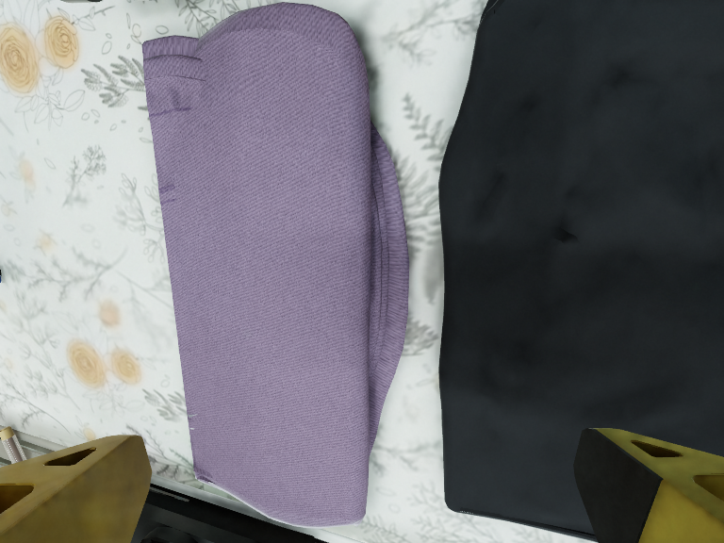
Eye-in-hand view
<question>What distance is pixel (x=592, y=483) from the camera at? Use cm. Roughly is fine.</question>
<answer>9</answer>
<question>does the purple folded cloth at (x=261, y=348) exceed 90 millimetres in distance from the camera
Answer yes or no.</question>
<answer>Yes</answer>
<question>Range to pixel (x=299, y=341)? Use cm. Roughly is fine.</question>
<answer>22</answer>
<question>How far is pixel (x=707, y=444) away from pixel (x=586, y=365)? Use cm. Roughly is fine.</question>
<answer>5</answer>
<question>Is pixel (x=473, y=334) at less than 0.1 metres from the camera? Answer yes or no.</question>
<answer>No</answer>
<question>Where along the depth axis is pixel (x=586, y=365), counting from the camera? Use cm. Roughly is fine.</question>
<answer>17</answer>
